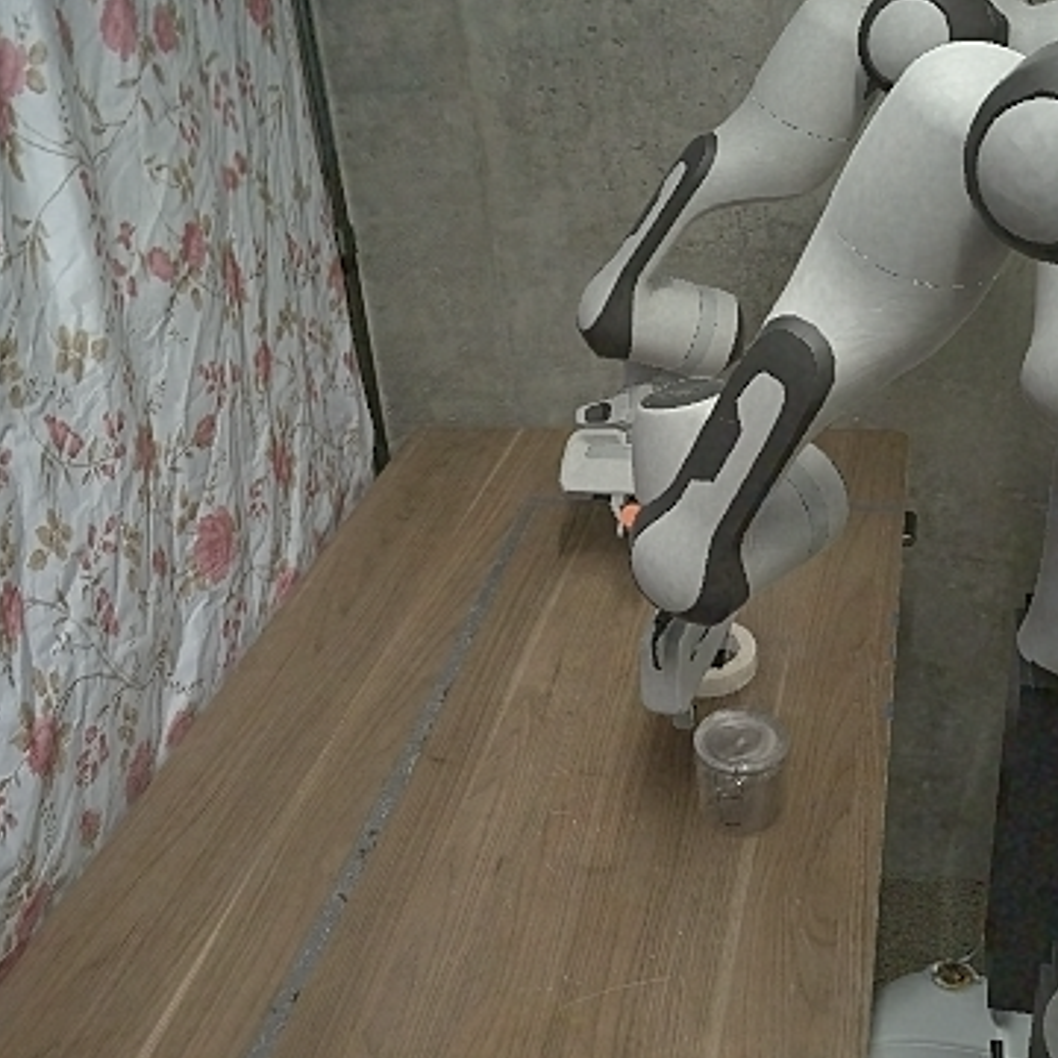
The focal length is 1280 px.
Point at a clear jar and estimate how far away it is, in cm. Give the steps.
Location: (756, 777)
Opposite edges: (742, 705), (742, 837)
Size in pixels = 837 − 705 = 132 px
Real size ≈ 11.8 cm
Depth = focal length × real size ÷ size in pixels = 1280 × 11.8 ÷ 132 = 114.4 cm
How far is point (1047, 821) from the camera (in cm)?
136.8
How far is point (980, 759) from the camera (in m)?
2.050
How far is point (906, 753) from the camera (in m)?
2.087
